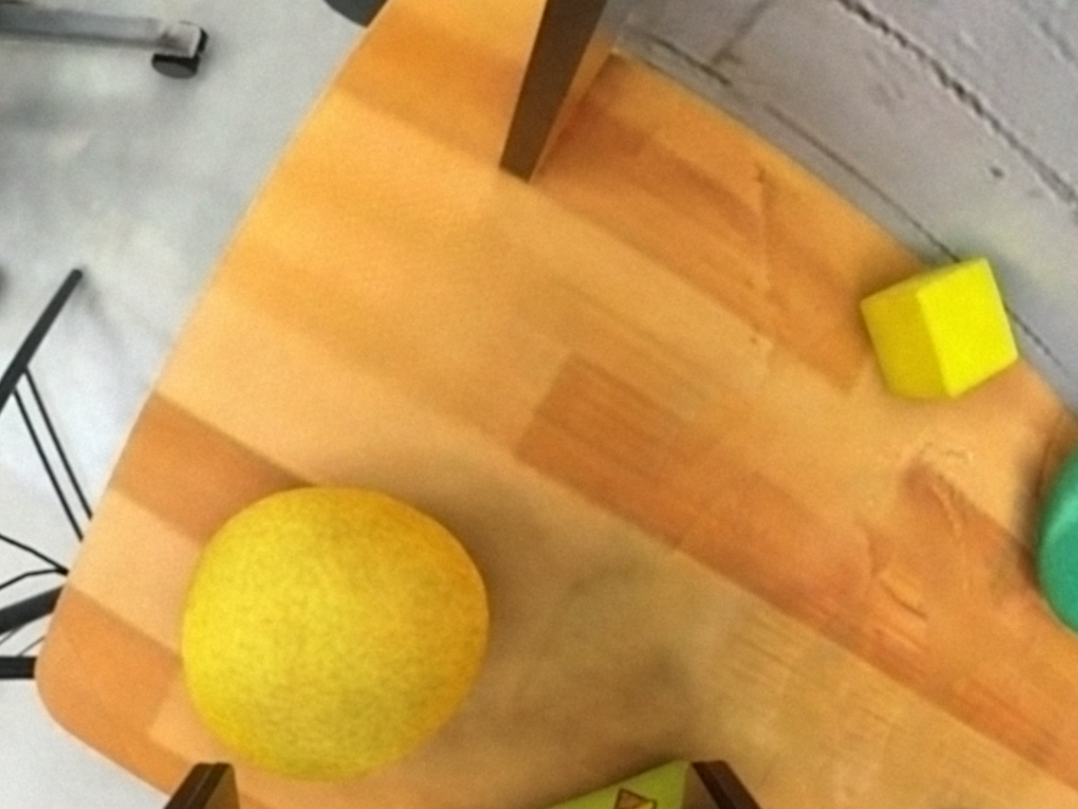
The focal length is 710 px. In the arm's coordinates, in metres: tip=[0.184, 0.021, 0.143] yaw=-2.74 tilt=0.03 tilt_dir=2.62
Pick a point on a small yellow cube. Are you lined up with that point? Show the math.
Small yellow cube: pixel (924, 345)
Where the gripper would land: (455, 689)
Error right in the image ~ 0.117 m
Error up in the image ~ 0.092 m
Image right, in the arm's axes = (cos(yaw), sin(yaw)) = (cos(-2.74), sin(-2.74)) = (-0.920, -0.391)
Image up, in the arm's axes = (-sin(yaw), cos(yaw)) = (0.391, -0.920)
Move = error right * image right + error up * image up = 0.117 * (-0.920, -0.391) + 0.092 * (0.391, -0.920) = (-0.072, -0.130) m
Target = tip + move = (0.184, 0.021) + (-0.072, -0.130) = (0.112, -0.109) m
Distance to move = sqrt((-0.072)**2 + (-0.130)**2) = 0.149 m
Lined up (within 0.02 m)? 0.149 >= 0.02, so no
